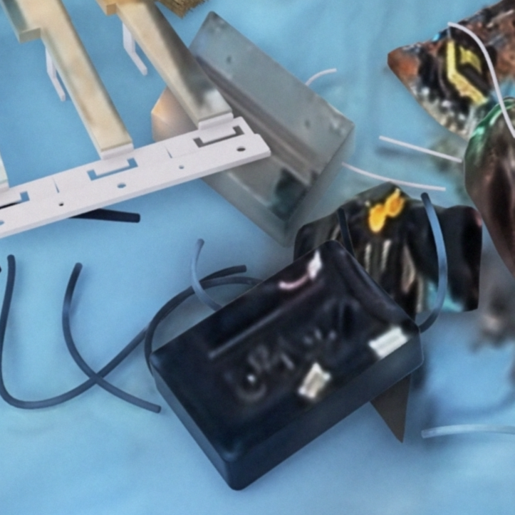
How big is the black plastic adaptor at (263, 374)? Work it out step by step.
Actual size ≈ 11.8 cm
Opposite edges: (186, 428), (384, 290)
Size in pixels = √((384 - 186)² + (428 - 290)²) = 241 px
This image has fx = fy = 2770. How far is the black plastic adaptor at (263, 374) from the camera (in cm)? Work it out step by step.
Distance = focal length · actual size / size in pixels = 2770 · 11.8 / 241 = 135.6 cm
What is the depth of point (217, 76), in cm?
148.0
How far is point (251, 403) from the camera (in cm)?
130.6
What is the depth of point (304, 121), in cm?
145.4
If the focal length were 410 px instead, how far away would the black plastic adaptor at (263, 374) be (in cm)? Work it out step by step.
Distance = focal length · actual size / size in pixels = 410 · 11.8 / 241 = 20.1 cm
